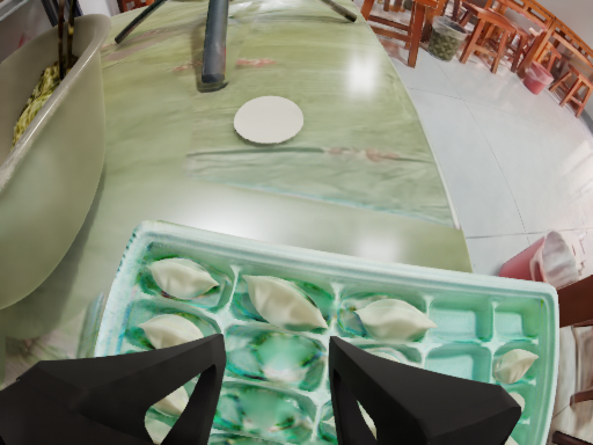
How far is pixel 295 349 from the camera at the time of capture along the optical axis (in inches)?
5.90

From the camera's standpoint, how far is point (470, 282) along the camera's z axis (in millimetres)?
141

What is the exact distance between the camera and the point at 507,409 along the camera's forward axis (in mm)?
22

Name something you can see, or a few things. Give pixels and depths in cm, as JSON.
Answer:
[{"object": "white dough wrapper", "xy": [269, 125], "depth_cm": 22.7}, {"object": "dumpling", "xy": [278, 297], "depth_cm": 14.1}, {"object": "phone tripod stand", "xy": [219, 26], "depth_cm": 23.9}, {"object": "chair", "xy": [412, 38], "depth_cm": 107.0}]

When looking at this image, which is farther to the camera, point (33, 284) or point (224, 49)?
point (224, 49)

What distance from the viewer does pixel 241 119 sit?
0.229m

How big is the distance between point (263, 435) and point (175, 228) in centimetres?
13.4

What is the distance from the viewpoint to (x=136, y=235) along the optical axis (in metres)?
0.142

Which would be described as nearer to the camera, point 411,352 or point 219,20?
point 411,352

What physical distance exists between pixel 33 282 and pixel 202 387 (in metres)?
0.158

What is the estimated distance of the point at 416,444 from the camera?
0.079 ft

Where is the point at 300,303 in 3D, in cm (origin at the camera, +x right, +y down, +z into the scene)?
(0.2, 4.4, 13.8)

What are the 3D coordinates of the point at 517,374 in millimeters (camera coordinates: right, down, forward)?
(163, 112, 121)

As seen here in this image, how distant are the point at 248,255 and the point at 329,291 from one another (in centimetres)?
5.4

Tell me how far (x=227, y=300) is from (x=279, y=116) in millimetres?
171

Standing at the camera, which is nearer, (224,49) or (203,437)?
(203,437)

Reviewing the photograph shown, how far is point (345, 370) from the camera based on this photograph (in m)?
0.066

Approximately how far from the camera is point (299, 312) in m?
0.139
